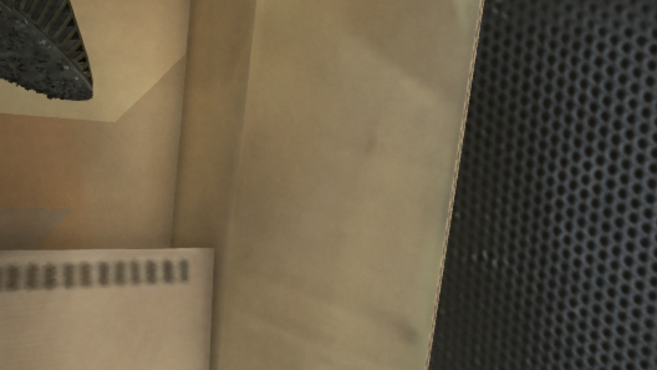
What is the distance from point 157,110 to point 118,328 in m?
0.111

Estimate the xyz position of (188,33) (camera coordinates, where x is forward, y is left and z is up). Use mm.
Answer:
(358, 67, 73)

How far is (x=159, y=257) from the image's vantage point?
306mm

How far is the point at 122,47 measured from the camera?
1.133 ft

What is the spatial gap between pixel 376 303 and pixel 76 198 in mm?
168

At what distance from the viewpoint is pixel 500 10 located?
37.1cm

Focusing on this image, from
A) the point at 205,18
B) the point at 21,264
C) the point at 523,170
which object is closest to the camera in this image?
the point at 21,264

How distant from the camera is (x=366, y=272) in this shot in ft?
0.841

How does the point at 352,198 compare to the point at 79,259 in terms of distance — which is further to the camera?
the point at 79,259

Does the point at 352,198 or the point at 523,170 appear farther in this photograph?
the point at 523,170

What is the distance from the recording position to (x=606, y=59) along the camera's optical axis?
0.339 m

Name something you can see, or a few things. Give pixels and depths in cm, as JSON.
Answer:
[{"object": "large cardboard box", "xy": [52, 163], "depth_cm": 34.2}]

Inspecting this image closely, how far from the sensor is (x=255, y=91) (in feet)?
0.942

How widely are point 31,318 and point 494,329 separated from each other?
0.239 m

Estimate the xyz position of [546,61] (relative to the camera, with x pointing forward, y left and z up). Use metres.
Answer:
(0.359, -0.106, 0.060)

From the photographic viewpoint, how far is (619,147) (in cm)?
34.2

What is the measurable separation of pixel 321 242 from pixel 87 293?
0.098 m

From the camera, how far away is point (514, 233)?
0.386 m
